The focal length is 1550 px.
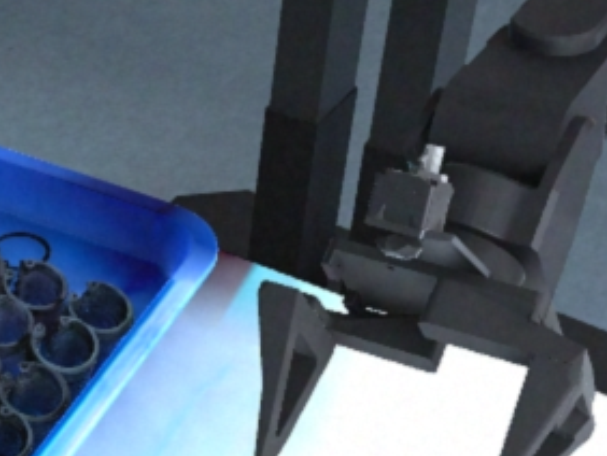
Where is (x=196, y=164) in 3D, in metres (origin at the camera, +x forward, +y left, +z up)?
(2.326, 0.160, 0.095)

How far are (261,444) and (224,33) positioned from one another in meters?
2.024

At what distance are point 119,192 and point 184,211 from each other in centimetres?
4.2

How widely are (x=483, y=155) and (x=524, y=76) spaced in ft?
0.155

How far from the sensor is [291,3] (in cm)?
127.0

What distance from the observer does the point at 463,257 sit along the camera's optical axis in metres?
0.660

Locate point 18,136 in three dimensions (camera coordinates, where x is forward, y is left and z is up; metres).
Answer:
(2.332, 0.433, 0.139)

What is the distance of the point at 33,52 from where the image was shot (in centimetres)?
253.8

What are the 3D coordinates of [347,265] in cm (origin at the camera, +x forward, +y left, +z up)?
(70.8, -2.0, -1.7)

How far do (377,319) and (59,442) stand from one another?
0.550 feet

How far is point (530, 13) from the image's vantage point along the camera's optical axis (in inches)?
30.01

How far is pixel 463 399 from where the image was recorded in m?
0.868

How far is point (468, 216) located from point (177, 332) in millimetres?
254

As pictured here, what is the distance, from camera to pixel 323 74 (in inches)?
50.88

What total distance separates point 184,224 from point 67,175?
0.084 m

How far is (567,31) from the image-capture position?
745 mm

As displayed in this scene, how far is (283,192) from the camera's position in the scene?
1.371 meters

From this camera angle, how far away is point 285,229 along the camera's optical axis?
1.390 metres
